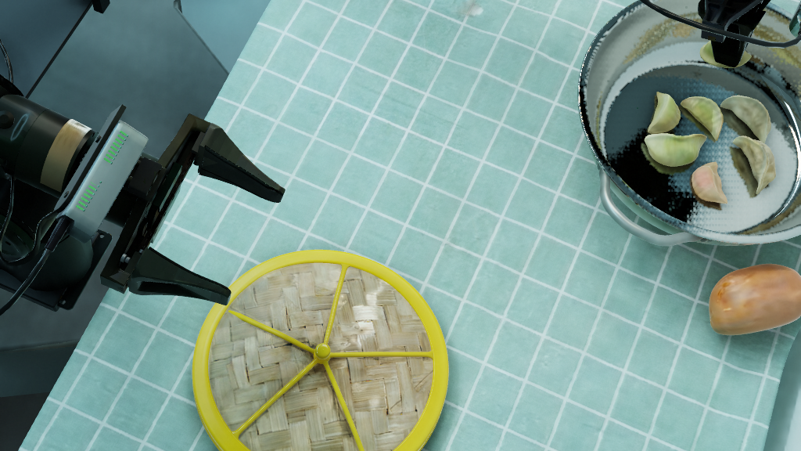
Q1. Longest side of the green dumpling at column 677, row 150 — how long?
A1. It comes to about 1.9 inches.

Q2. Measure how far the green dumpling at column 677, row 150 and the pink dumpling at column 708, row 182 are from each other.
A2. Best guess: 1.7 inches.

